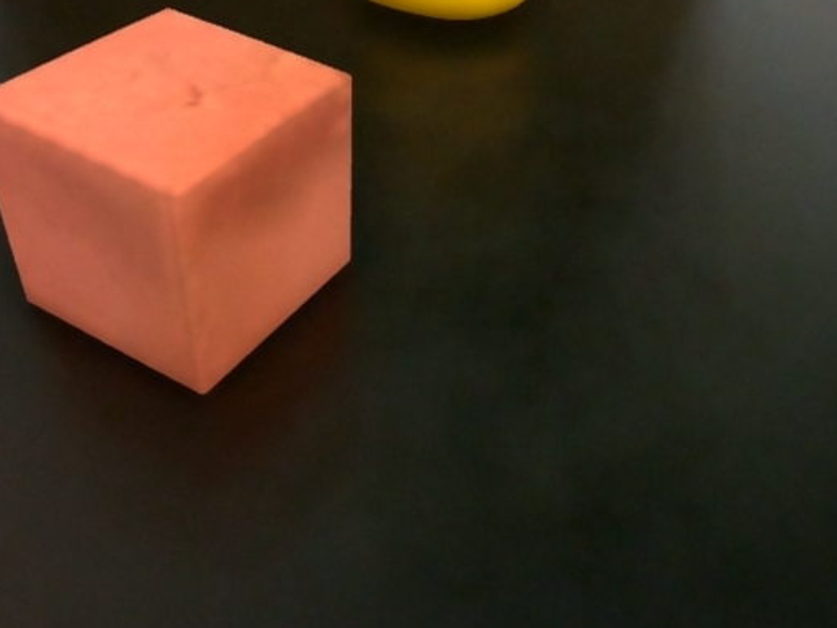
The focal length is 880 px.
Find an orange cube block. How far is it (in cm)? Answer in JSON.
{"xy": [172, 246], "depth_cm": 10.3}
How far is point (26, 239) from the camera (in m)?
0.119
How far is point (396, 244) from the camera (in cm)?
14.9
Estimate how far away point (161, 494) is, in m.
0.107
